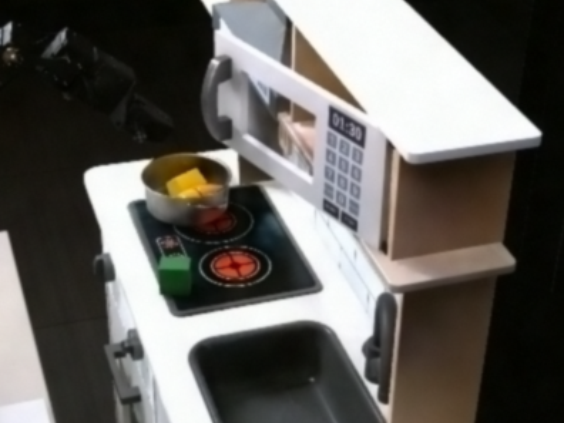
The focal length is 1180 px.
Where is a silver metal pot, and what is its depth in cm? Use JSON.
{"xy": [221, 175], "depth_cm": 164.8}
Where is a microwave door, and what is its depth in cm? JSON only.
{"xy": [298, 144], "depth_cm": 116.3}
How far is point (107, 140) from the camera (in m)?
2.928
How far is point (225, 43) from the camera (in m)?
1.189
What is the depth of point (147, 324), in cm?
141.9
